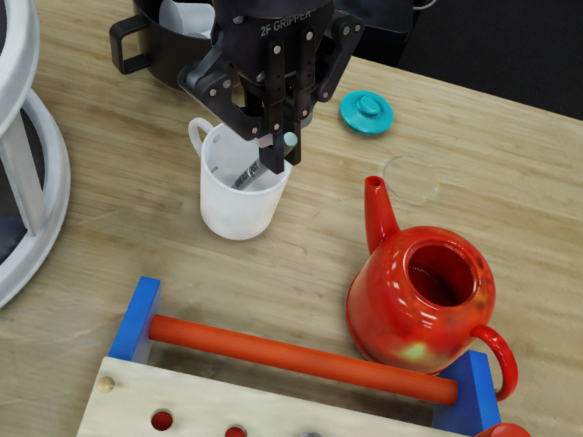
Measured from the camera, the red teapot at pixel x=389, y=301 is 454 millimeters away.
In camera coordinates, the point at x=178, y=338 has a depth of 423 millimeters.
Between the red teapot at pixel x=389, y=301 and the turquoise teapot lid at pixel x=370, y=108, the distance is 240 millimeters.
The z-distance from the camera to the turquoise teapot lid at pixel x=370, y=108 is 624 millimeters.
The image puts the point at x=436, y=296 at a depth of 545 millimeters.
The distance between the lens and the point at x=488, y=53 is 1960 millimeters.
